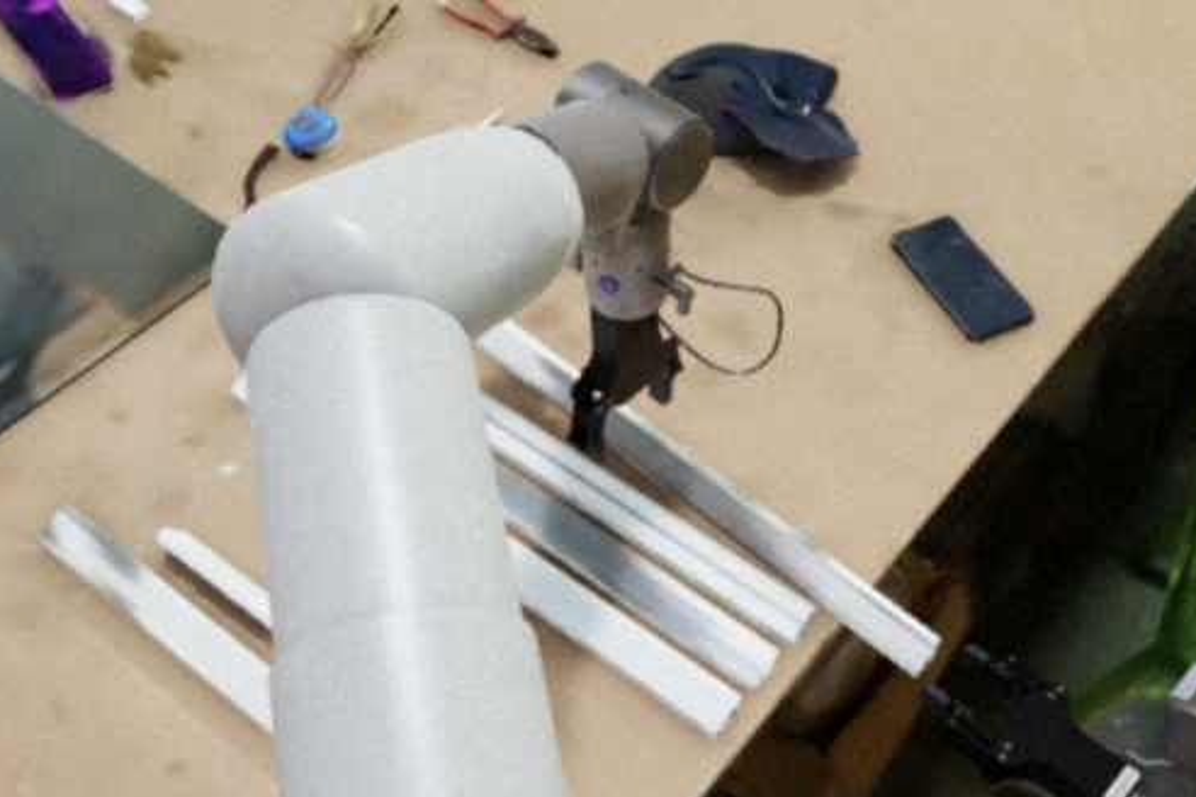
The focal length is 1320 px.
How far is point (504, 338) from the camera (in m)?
1.11
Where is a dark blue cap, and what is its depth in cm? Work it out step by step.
Location: (747, 122)
Endpoints: (751, 154), (757, 46)
Size in pixels = √((757 - 751)² + (154 - 46)²) = 108 px
True size ≈ 10.2 cm
Distance from the camera = focal length × true size / size in pixels = 1320 × 10.2 / 108 = 124.7 cm
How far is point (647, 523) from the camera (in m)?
1.01
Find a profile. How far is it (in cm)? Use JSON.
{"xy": [715, 569], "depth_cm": 99.0}
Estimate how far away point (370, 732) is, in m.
0.40
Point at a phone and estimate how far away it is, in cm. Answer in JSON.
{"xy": [941, 244], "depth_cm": 121.3}
